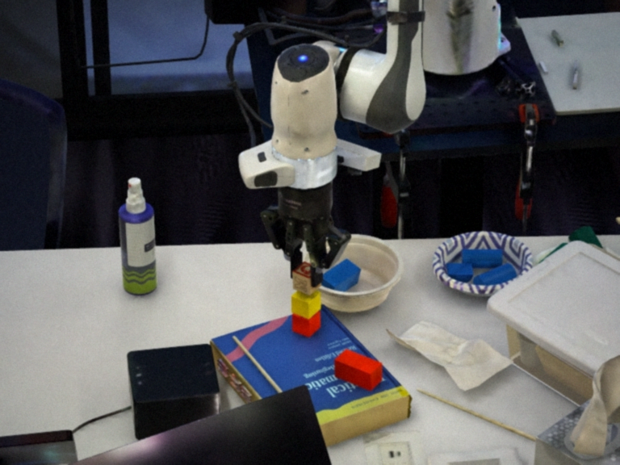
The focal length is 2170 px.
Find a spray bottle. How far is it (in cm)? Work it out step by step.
Position in the image: (132, 227)
Edge pixels: (121, 250), (155, 248)
Size in the image = √((155 − 121)² + (250 − 248)²) = 34 px
Actual size ≈ 5.0 cm
Distance from the camera = focal length × actual size ÷ size in the image = 2170 × 5.0 ÷ 34 = 319.1 cm
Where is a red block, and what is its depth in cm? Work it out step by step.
Position in the image: (358, 374)
Edge pixels: (334, 360), (381, 379)
Size in the image = √((381 − 334)² + (379 − 360)²) = 51 px
Actual size ≈ 7.0 cm
Distance from the camera = focal length × actual size ÷ size in the image = 2170 × 7.0 ÷ 51 = 297.8 cm
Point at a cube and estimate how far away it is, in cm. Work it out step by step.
Position in the image: (304, 287)
Edge pixels: (295, 268), (314, 291)
Size in the image = √((314 − 295)² + (291 − 268)²) = 30 px
Actual size ≈ 4.1 cm
Distance from the camera = focal length × actual size ÷ size in the image = 2170 × 4.1 ÷ 30 = 296.6 cm
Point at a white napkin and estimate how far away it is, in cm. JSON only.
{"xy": [471, 363], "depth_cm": 304.4}
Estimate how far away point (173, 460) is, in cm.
266.8
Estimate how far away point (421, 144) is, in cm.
328.4
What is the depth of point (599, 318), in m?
2.960
